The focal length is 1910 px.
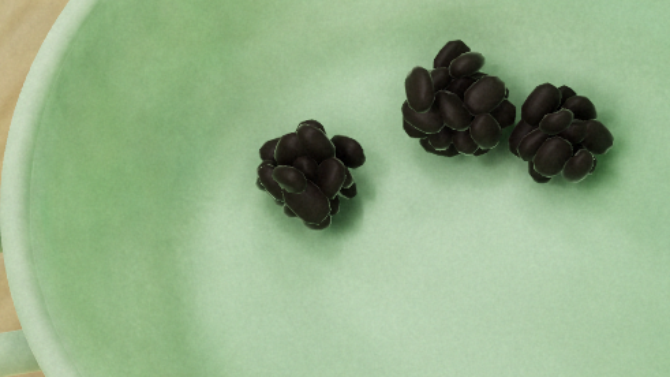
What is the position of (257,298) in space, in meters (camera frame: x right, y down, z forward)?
(-0.016, 0.023, 0.401)

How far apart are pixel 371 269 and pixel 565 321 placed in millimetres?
42

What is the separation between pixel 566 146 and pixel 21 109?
111mm

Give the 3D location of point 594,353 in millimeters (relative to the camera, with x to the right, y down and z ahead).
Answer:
(52, 33, 385)

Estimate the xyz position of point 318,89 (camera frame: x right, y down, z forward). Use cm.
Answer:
(-0.4, -2.2, 42.2)

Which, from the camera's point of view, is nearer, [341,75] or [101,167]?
[101,167]

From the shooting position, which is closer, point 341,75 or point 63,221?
point 63,221

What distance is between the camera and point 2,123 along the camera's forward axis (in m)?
0.432

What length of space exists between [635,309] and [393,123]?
2.68 inches

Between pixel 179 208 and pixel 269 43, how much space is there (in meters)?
0.042

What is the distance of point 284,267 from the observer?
0.403 metres

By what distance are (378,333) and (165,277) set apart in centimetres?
4.7

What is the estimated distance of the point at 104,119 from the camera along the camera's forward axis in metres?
0.395

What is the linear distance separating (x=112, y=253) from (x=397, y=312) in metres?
0.060

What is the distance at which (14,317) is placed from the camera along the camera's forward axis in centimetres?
40.8

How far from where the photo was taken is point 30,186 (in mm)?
363

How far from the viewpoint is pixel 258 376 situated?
15.45 inches

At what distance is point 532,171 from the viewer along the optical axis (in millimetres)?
402

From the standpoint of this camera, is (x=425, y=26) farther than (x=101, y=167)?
Yes

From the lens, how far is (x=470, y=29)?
420 mm

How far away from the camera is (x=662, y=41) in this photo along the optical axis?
1.311ft
